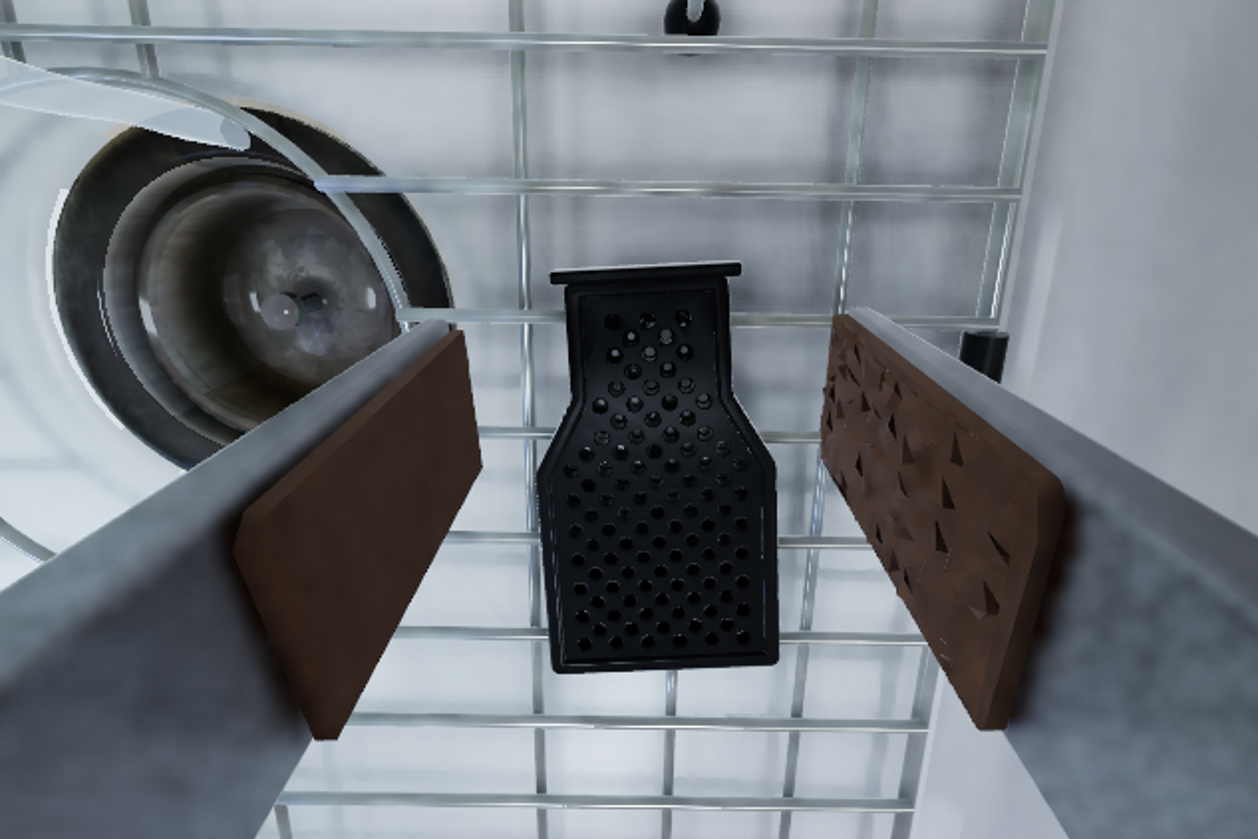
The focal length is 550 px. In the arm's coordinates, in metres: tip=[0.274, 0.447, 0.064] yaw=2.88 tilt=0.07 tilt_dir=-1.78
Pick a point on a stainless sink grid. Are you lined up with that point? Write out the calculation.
Stainless sink grid: at (980, 350)
Spot straight below the gripper: (649, 320)
Error right in the picture ≈ 0.072 m
Error up in the picture ≈ -0.003 m
Picture right, in the arm's axes = (cos(yaw), sin(yaw)) = (cos(2.88), sin(2.88)) = (-0.966, 0.259)
Picture up, in the arm's axes = (-sin(yaw), cos(yaw)) = (-0.259, -0.966)
Move = error right × picture right + error up × picture up = 0.072 × (-0.966, 0.259) + (-0.003) × (-0.259, -0.966) = (-0.069, 0.022) m
Target = tip + move = (0.274, 0.447) + (-0.069, 0.022) = (0.205, 0.469) m
Length of the move = √((-0.069)² + 0.022²) = 0.072 m
Lined up (within 0.02 m)? 0.072 ≥ 0.02, so no
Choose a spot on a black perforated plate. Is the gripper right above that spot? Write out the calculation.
Black perforated plate: at (704, 593)
Spot straight below the gripper: (649, 320)
Error right in the picture ≈ 0.012 m
Error up in the picture ≈ -0.055 m
Picture right, in the arm's axes = (cos(yaw), sin(yaw)) = (cos(2.88), sin(2.88)) = (-0.966, 0.259)
Picture up, in the arm's axes = (-sin(yaw), cos(yaw)) = (-0.259, -0.966)
Move = error right × picture right + error up × picture up = 0.012 × (-0.966, 0.259) + (-0.055) × (-0.259, -0.966) = (0.003, 0.056) m
Target = tip + move = (0.274, 0.447) + (0.003, 0.056) = (0.277, 0.503) m
Length of the move = √(0.003² + 0.056²) = 0.056 m
Lined up (within 0.02 m)? 0.056 ≥ 0.02, so no
